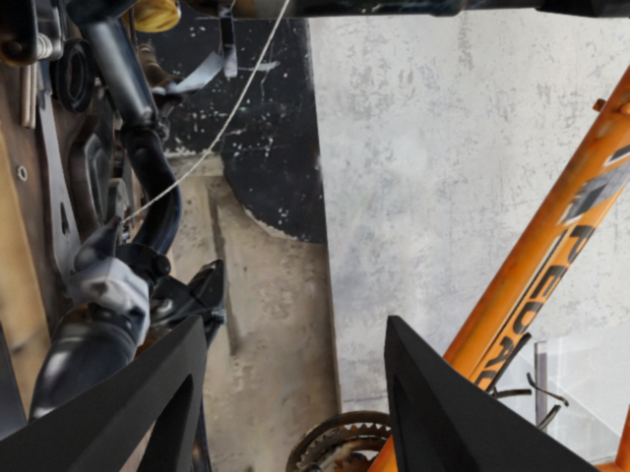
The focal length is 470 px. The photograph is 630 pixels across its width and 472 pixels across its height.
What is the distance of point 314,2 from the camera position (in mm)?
422

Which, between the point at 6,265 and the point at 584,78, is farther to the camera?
the point at 584,78

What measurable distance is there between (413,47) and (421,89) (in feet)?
0.22

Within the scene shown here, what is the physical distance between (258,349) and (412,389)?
2.518ft

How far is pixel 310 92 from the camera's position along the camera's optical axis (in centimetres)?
73.5

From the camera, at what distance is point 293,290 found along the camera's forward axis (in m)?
0.82

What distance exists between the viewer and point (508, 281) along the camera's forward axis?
473 mm

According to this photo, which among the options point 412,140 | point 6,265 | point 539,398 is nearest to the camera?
point 6,265

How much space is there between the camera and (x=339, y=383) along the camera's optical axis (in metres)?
0.83

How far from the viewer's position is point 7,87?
0.23 meters

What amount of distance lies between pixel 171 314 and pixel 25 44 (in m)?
0.16

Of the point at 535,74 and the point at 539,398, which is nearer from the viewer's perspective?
the point at 535,74

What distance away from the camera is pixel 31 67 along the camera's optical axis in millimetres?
232

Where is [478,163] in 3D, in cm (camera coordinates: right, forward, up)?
(28.1, 81.1, 12.4)

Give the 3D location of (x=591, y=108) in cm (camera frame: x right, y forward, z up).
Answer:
(48.6, 83.3, 22.4)

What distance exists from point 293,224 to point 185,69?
28.4 centimetres

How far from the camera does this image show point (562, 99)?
819 mm
